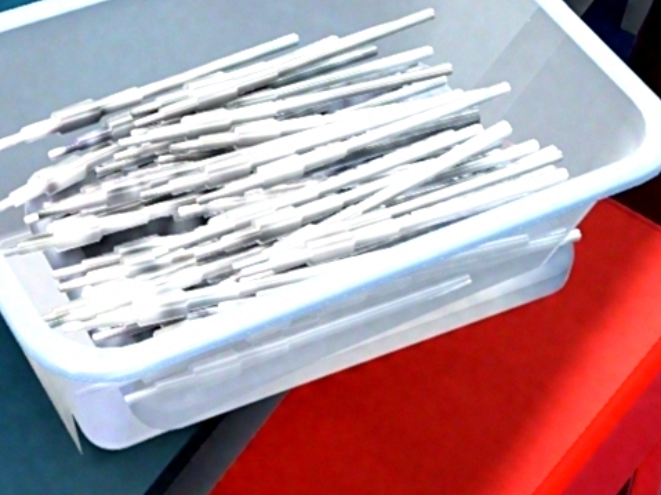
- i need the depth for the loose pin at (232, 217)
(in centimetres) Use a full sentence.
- Seen from the camera, the loose pin at (232, 217) lies at a depth of 49.4 cm.
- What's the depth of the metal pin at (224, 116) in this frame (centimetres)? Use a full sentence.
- The camera is separated from the metal pin at (224, 116) by 51.2 cm.
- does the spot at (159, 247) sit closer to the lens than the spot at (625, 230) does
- Yes
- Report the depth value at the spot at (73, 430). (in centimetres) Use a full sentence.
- The distance between the lens and the spot at (73, 430) is 46.7 cm.
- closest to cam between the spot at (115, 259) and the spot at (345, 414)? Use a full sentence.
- Comparing how far the spot at (115, 259) and the spot at (345, 414) are from the camera, the nearer is the spot at (115, 259).
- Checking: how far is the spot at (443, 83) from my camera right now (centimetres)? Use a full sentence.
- The spot at (443, 83) appears at a camera distance of 56.1 cm.
